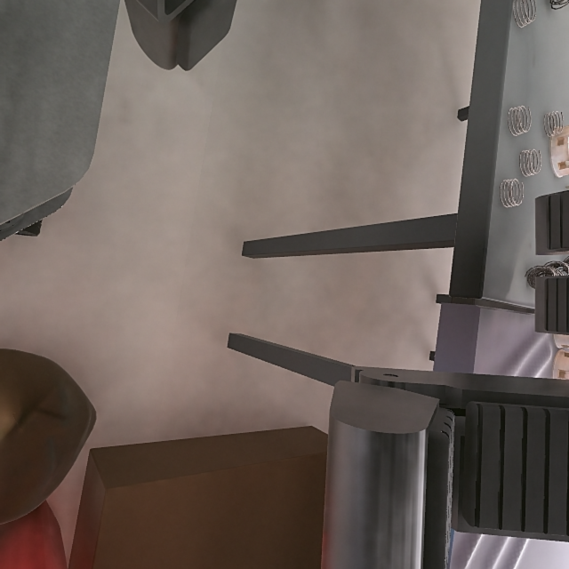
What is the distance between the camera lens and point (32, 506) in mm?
576

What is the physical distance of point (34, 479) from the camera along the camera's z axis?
550mm

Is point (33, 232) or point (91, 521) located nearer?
point (33, 232)

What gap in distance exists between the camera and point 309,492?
89.9 cm

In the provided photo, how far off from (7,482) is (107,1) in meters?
0.651

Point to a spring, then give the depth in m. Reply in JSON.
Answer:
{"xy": [539, 269], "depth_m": 0.417}

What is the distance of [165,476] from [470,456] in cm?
75.7

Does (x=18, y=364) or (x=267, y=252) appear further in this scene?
(x=267, y=252)

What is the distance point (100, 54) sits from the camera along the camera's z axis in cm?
38.5

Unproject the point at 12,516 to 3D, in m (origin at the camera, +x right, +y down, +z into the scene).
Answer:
(-0.426, 0.363, 0.557)

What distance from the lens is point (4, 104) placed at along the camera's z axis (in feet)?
1.106

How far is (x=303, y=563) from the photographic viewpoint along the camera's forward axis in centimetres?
89.3

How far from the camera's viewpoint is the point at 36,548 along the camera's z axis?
53.8 centimetres

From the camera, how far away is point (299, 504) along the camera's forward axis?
2.882 feet

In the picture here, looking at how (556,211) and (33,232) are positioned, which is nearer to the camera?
(556,211)

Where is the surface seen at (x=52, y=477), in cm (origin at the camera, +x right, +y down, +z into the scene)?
(-38.1, 31.7, 58.1)

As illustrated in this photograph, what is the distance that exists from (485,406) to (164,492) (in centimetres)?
76.6

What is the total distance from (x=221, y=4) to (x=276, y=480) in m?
0.919
